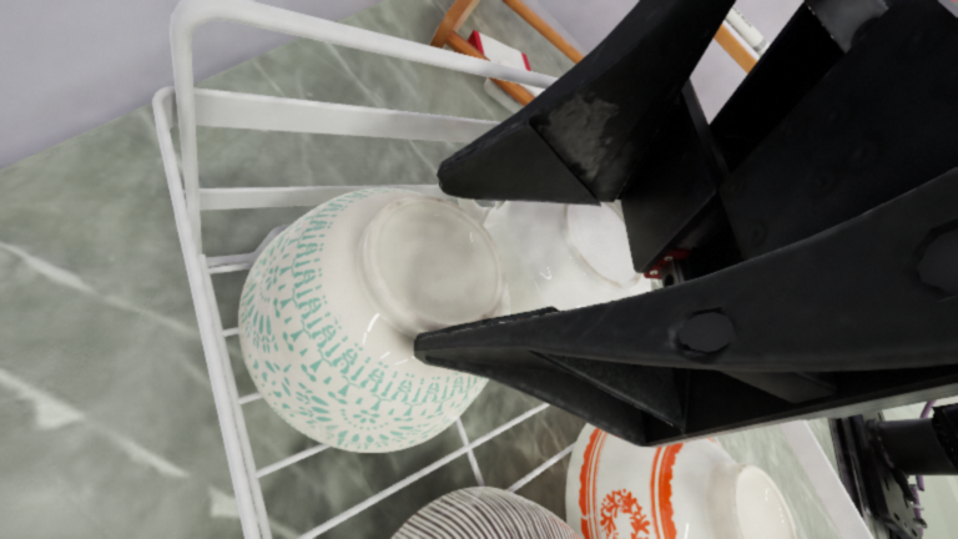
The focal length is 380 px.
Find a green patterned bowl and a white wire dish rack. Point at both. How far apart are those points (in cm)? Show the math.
Green patterned bowl: pixel (307, 356), depth ~ 12.4 cm
White wire dish rack: pixel (235, 110), depth ~ 12.0 cm
Gap across the image ~ 8.1 cm
Depth gap = 12.4 - 12.0 = 0.4 cm
Distance = sqrt(gap across the image**2 + depth gap**2) = sqrt(8.1**2 + 0.4**2) = 8.1 cm
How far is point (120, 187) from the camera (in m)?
0.19
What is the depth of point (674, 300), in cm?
7.4
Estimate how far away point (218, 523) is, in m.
0.16
